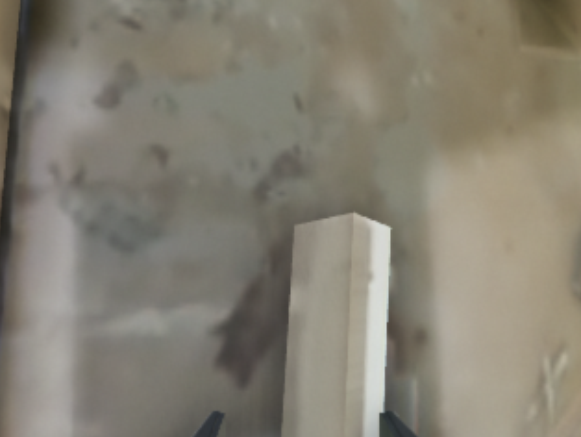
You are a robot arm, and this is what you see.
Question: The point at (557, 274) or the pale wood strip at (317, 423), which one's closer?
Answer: Of the pale wood strip at (317, 423) and the point at (557, 274), the shallower in depth is the pale wood strip at (317, 423).

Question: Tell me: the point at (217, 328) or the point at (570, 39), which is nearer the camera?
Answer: Between the point at (217, 328) and the point at (570, 39), the one closer to the camera is the point at (217, 328).

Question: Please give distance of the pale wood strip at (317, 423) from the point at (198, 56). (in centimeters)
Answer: Measured in 3D, the distance from the pale wood strip at (317, 423) to the point at (198, 56) is 9.1 cm.

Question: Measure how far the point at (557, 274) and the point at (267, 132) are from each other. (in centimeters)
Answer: The straight-line distance between the point at (557, 274) and the point at (267, 132) is 8.5 cm.

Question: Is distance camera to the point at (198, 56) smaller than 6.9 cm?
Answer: no

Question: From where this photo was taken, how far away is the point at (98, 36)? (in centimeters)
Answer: The camera sees the point at (98, 36) at a depth of 9.0 cm.

